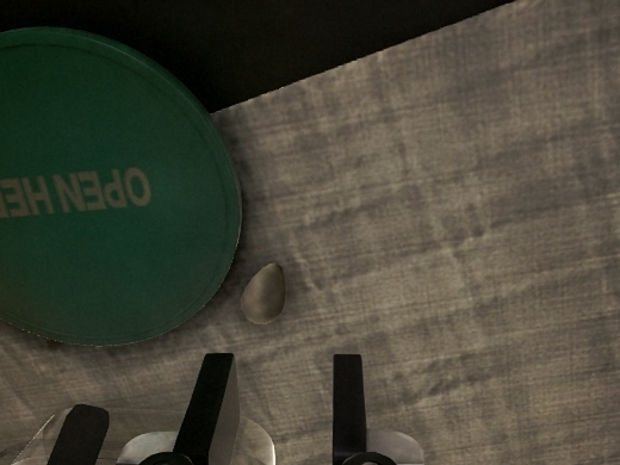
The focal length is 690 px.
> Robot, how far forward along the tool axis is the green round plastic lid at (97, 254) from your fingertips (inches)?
1.0 inches
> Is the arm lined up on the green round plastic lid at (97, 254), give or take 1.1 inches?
no
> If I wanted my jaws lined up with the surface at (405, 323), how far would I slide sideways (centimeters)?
3.4 centimeters right
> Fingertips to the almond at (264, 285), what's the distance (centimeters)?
2.9 centimeters
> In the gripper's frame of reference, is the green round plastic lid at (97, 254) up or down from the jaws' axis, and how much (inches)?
0.9 inches up
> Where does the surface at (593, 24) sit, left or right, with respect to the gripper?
right
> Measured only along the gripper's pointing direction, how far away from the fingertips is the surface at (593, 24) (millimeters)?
32 millimeters
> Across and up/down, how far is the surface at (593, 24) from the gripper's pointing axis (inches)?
2.9 inches right and 3.2 inches up
